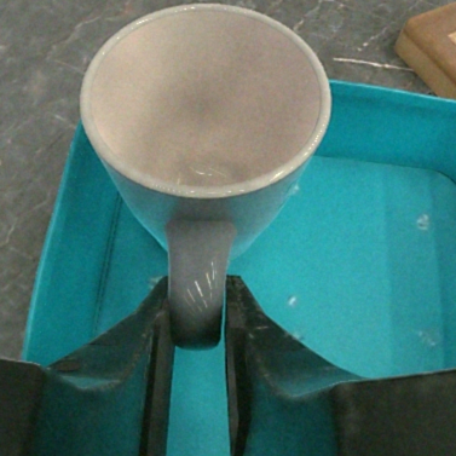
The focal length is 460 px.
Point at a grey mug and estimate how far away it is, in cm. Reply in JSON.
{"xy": [230, 92], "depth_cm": 17.1}
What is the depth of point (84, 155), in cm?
17.3
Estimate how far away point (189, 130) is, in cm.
18.8
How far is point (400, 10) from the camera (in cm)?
28.6
